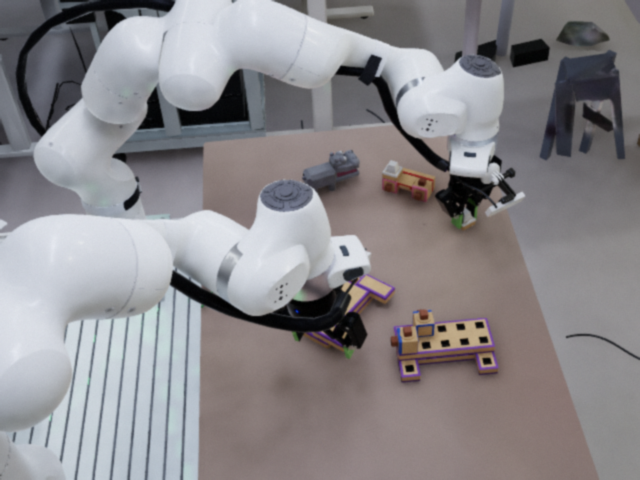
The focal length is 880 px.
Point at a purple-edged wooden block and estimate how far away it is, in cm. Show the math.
Pixel: (375, 288)
Edge pixels: (359, 280), (391, 296)
Size in pixels = √((391 - 359)² + (296 - 280)²) = 36 px
Real size ≈ 6.5 cm
Distance from the camera = focal length × real size / size in pixels = 880 × 6.5 / 36 = 158.9 cm
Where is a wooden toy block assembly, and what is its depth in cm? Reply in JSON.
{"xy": [421, 189], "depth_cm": 173.7}
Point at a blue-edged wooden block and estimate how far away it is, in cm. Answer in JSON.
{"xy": [427, 320], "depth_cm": 145.0}
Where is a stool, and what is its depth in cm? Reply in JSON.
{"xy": [594, 83], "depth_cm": 280.4}
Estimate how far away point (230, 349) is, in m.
1.513
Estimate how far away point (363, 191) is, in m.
1.788
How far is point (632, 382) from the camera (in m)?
2.465
